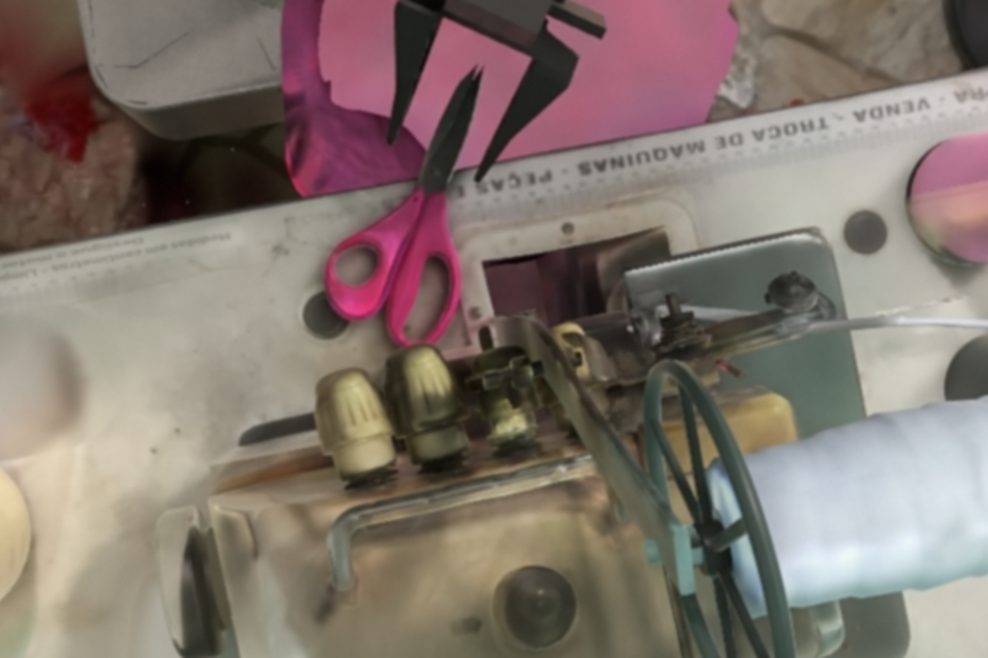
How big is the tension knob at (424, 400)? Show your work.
Physical size ≈ 4.6 cm
Edge pixels: (407, 345), (441, 456)
Size in the image = √((441 - 407)² + (456 - 345)²) = 116 px
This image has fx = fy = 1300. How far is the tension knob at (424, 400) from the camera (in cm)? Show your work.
Depth = focal length × physical size / size in the image = 1300 × 4.6 / 116 = 51.6 cm
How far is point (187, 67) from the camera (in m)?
1.179
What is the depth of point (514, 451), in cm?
51.4
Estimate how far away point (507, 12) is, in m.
0.553
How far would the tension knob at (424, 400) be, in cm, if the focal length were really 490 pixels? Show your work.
Depth = focal length × physical size / size in the image = 490 × 4.6 / 116 = 19.4 cm
